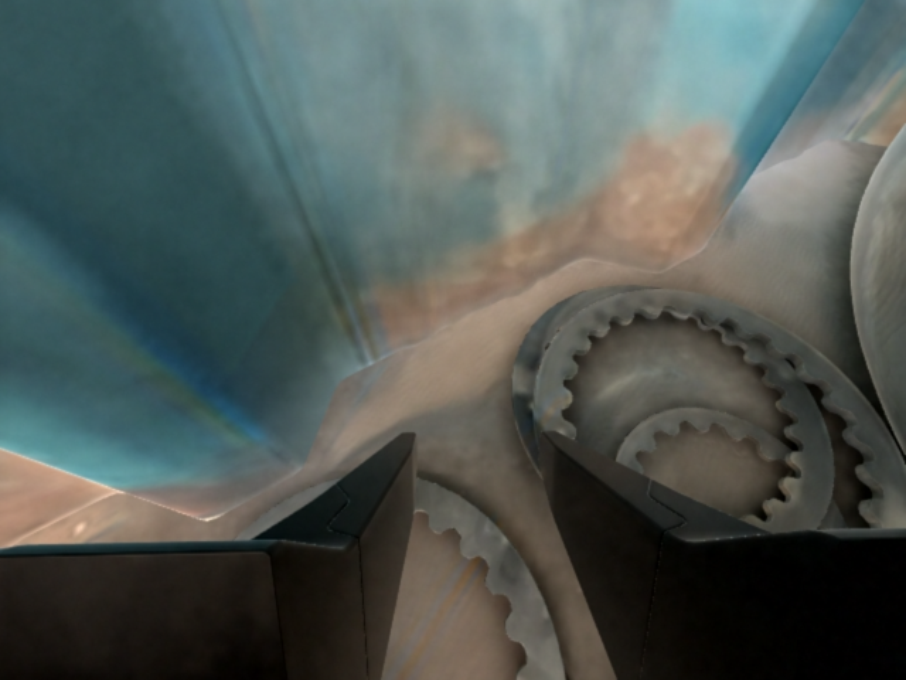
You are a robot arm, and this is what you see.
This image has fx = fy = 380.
Q1. How far do the fingertips need to slide left or right to match up with the small toothed steel ring at <639, 432>, in m? Tell me briefly.
A1. 0.065m to the right to line up with the small toothed steel ring at <639, 432>.

Q2. pointing line of jaws within 0.04m of the spot at pixel <555, 184>
A2. no

Q3. Next target the spot at pixel <26, 469>: what gripper-frame move gets the fingertips there, in m? Tell me briefly.
A3. The spot at pixel <26, 469> is 0.131m to the left, 0.008m down and 0.006m forward.

